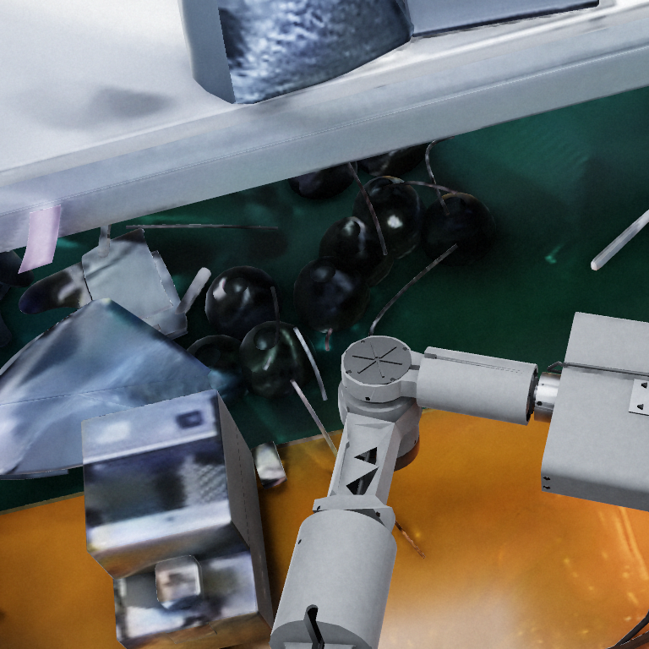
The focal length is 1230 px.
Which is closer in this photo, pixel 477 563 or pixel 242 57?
pixel 242 57

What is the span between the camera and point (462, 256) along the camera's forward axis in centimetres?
126.0

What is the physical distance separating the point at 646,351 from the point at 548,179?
1.449 ft

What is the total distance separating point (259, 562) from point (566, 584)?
268 millimetres

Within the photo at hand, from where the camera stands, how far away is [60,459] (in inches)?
45.78

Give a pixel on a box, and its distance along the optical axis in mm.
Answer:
(163, 502), 1026 mm

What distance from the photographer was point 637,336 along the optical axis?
35.79 inches

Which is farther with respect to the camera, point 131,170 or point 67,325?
point 67,325

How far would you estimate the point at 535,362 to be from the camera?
1194 millimetres

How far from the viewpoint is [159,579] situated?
3.410 ft

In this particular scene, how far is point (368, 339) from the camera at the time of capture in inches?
38.19

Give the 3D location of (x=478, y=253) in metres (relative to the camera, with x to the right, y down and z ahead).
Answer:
(0.158, -0.072, 1.263)

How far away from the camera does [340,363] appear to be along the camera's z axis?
48.73 inches

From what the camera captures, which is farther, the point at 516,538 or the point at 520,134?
the point at 520,134

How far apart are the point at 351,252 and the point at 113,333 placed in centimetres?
28.1

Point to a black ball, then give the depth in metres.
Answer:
(343, 237), 1.266 metres

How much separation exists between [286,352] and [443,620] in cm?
30.3

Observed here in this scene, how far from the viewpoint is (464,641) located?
1052 millimetres

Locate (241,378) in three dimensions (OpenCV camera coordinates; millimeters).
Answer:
(-83, 53, 1228)

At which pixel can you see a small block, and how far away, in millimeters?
[270,461], 1170 millimeters
